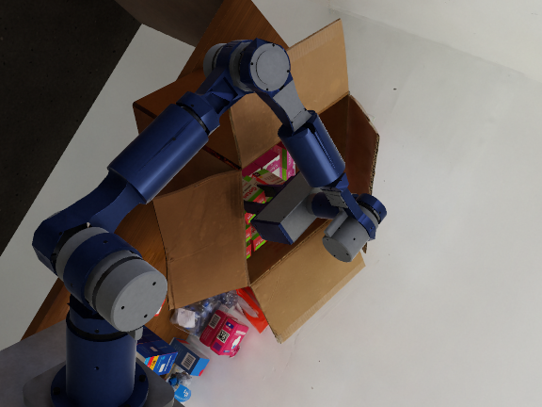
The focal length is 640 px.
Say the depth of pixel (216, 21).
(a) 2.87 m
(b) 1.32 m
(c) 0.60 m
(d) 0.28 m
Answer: b
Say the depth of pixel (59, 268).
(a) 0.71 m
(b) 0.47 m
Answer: a
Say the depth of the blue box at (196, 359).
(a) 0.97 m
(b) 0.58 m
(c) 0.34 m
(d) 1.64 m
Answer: d
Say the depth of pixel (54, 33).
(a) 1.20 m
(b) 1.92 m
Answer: b
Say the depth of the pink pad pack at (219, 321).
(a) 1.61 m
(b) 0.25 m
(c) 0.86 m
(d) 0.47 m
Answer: a
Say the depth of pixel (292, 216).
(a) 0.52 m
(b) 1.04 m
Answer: b
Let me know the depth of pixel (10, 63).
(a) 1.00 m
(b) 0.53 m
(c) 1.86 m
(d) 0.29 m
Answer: c
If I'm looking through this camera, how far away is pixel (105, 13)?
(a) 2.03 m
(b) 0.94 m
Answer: a
